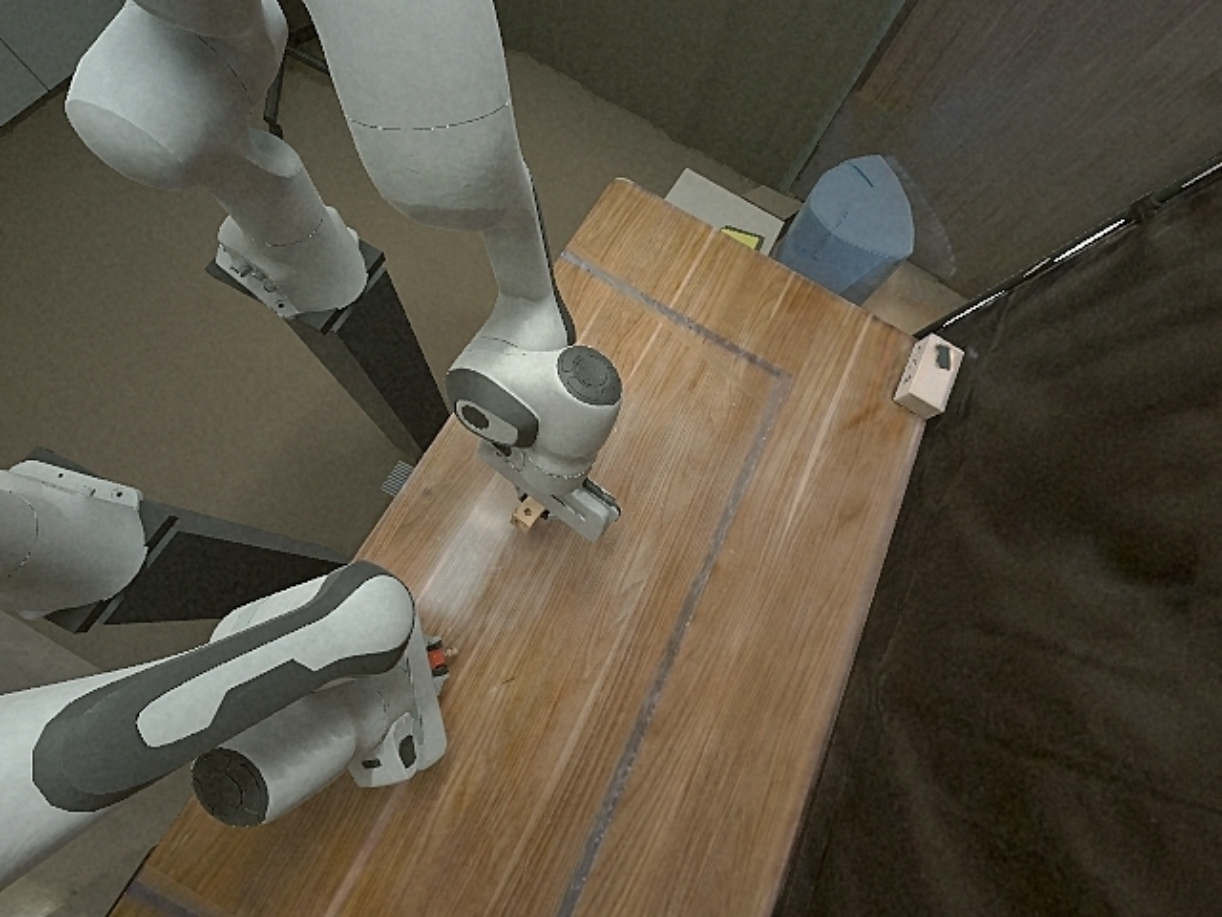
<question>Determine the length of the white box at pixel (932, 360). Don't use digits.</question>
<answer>one hundred forty-eight millimetres</answer>
